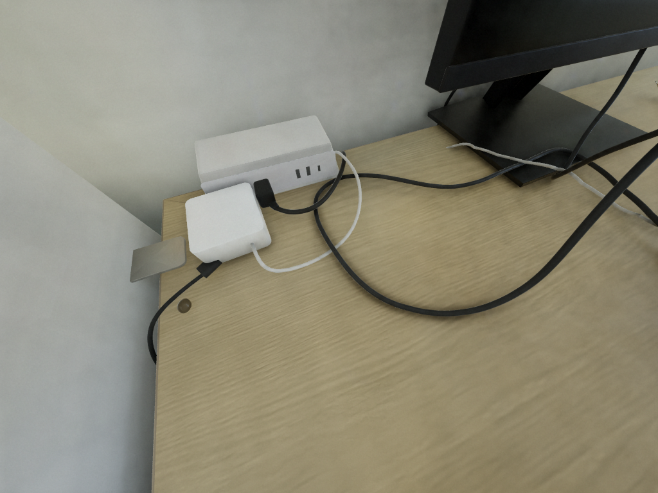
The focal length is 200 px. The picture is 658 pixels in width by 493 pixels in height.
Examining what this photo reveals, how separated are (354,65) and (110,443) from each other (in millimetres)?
471

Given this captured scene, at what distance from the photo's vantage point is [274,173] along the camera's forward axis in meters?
0.274

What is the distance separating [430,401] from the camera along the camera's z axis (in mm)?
170

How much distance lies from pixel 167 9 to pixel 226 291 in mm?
275

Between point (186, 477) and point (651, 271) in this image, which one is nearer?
point (186, 477)

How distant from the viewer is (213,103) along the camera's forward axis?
258 millimetres

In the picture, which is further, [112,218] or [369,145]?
[369,145]

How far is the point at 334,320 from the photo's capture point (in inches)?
8.09

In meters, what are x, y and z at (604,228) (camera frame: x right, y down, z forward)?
(0.344, -0.022, 0.254)

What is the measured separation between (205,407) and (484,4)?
14.36 inches

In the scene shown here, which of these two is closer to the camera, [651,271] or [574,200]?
[651,271]

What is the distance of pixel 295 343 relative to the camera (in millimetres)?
195

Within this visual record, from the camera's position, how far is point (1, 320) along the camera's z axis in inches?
4.98

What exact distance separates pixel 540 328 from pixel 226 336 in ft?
1.001

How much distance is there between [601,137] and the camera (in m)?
0.332

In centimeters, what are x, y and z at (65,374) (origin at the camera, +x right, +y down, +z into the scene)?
(-19.0, 9.2, 14.7)

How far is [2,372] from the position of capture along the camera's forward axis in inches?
4.71
